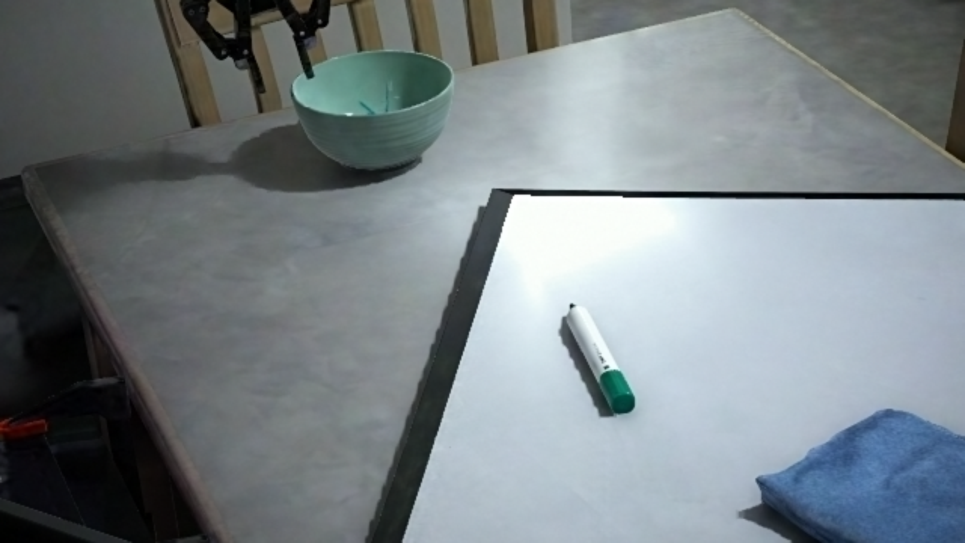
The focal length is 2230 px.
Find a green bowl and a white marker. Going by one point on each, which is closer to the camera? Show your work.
Green bowl: pixel (382, 103), depth ≈ 210.4 cm
White marker: pixel (588, 328), depth ≈ 169.5 cm
Compare the depths: 169.5 < 210.4
Closer to the camera: white marker
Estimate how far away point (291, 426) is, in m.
1.66
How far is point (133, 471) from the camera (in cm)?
174.1
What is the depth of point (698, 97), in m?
2.13
